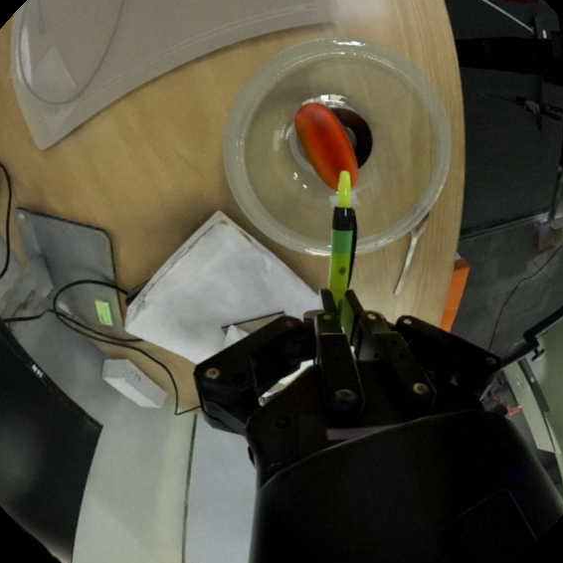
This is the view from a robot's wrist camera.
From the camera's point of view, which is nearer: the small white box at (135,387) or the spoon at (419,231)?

the spoon

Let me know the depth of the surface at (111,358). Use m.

0.487 m

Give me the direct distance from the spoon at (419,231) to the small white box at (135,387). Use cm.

62.9 cm

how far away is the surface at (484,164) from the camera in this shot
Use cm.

84.3 cm

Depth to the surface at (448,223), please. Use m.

0.282 m

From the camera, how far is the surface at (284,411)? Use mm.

72 mm

